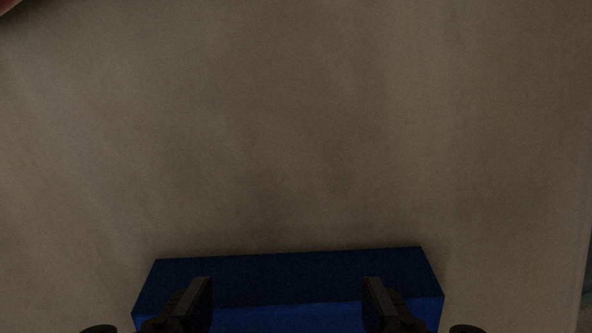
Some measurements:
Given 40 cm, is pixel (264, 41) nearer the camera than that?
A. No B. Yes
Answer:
B
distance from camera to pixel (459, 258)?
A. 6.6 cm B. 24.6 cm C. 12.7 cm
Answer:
B
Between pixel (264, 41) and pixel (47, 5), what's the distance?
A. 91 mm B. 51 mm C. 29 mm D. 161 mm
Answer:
A
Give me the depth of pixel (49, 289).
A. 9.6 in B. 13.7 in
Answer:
A
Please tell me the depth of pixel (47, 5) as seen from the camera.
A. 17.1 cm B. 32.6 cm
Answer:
A
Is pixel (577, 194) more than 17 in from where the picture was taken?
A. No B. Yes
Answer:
A
